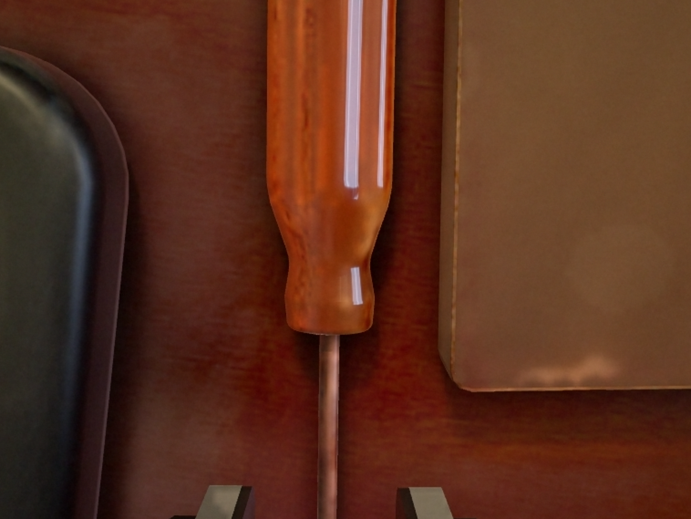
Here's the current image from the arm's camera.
1. camera distance: pixel (193, 460) less than the orange handled screwdriver seen at (314, 15)? Answer yes or no.
no
2. I want to know how far pixel (186, 90) is from pixel (469, 63). Reply in plain English.
My estimate is 56 mm.
3. What is the distance between the camera and pixel (632, 122)? Reply in plain English.
Close to 171 mm.
